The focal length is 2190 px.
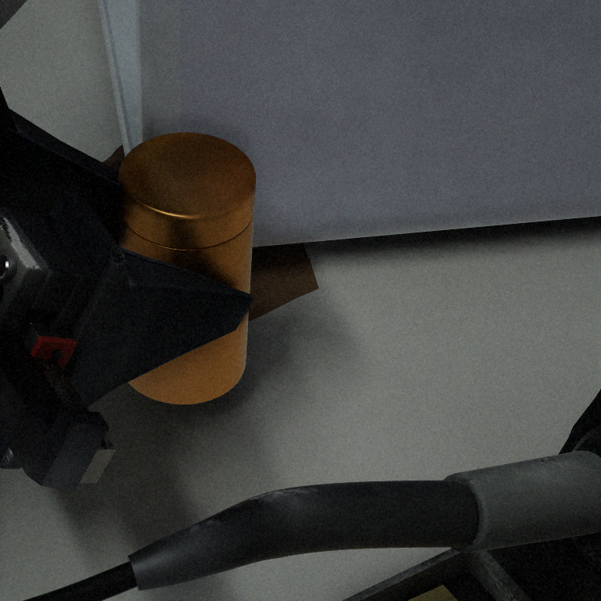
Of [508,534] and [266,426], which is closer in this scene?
[508,534]

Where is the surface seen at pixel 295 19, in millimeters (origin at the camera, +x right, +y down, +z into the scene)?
(-1, -72, 558)

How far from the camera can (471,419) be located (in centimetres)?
58.1

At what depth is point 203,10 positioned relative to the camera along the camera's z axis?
21.70 inches

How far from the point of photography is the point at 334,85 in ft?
1.89

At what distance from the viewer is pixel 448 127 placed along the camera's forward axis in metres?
0.59

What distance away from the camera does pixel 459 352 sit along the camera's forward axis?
0.60 m

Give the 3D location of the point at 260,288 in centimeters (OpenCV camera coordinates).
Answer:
(-1.1, -0.3, 61.7)

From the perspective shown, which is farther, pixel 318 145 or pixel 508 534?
pixel 318 145

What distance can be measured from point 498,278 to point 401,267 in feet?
0.09

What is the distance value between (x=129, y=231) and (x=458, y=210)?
117mm

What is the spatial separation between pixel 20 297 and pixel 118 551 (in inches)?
4.08

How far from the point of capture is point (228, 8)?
0.55m

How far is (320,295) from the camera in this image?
61.6 centimetres

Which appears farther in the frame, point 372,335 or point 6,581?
point 372,335

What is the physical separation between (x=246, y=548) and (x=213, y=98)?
18.4 centimetres

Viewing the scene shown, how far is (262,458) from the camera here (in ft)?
1.87

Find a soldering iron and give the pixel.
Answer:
[476,503]
